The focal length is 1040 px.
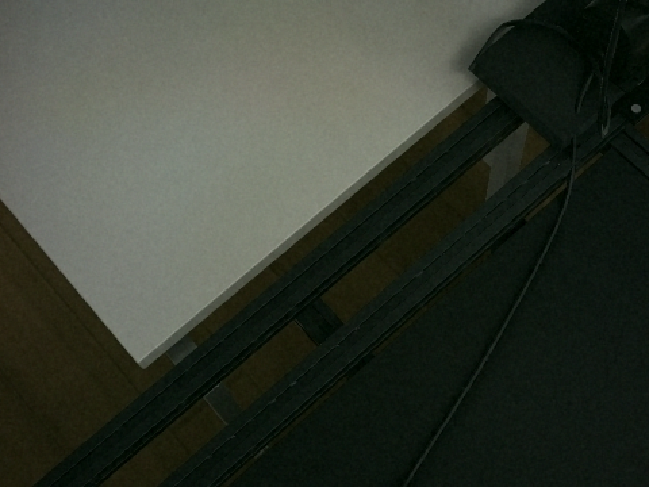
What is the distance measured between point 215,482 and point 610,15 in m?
0.523

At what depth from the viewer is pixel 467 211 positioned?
177.8 cm

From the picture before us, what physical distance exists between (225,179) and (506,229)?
0.275m

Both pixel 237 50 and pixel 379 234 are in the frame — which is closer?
pixel 379 234

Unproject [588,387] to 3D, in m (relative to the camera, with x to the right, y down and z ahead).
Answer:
(0.233, 0.127, 0.905)

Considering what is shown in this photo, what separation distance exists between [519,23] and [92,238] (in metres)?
0.456

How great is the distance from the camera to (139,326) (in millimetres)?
961

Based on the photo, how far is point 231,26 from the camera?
107.1 centimetres

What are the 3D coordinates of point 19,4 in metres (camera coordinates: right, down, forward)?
(-0.321, -0.251, 1.101)

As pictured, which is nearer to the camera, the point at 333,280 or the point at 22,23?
the point at 333,280

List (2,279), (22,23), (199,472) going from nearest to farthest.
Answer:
(199,472)
(22,23)
(2,279)

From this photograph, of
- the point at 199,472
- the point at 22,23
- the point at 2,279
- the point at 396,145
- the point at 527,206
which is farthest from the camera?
the point at 2,279

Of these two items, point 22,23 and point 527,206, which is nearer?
point 527,206

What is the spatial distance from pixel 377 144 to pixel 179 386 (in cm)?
30.1

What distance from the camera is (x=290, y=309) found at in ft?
3.044

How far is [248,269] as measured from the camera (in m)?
0.973

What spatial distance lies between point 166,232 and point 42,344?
844mm

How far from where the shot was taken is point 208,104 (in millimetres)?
1040

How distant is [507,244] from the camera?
95.9 cm

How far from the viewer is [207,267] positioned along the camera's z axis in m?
0.977

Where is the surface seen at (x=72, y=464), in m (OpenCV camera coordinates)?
(-0.216, 0.189, 0.893)

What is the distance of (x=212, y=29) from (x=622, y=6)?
19.67 inches

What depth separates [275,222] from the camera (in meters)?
0.988
